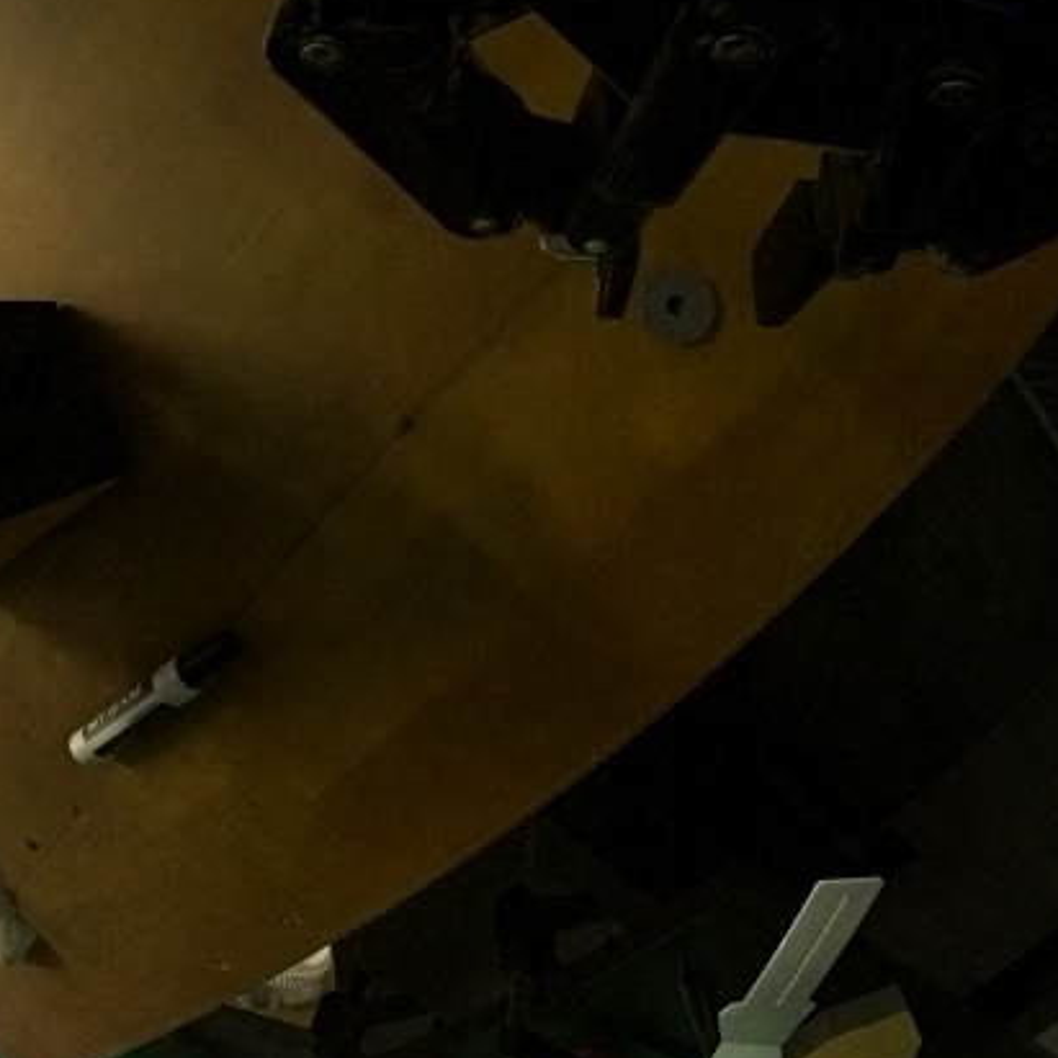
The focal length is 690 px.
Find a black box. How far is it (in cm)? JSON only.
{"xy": [24, 474], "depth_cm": 17.9}
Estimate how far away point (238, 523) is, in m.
0.240
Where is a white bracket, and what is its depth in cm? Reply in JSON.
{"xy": [760, 1046], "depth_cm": 32.7}
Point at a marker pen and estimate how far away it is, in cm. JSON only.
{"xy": [114, 734], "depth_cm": 24.2}
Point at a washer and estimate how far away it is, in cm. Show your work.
Position in the image: (655, 302)
Edge pixels: (649, 278), (705, 334)
Apparent span = sqrt((705 - 649)^2 + (334 - 278)^2) = 79 px
Real span ≈ 2.6 cm
Depth = focal length * real span / apparent span = 690 * 2.6 / 79 = 22.7 cm
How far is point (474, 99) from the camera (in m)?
0.110
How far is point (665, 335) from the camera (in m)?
0.222
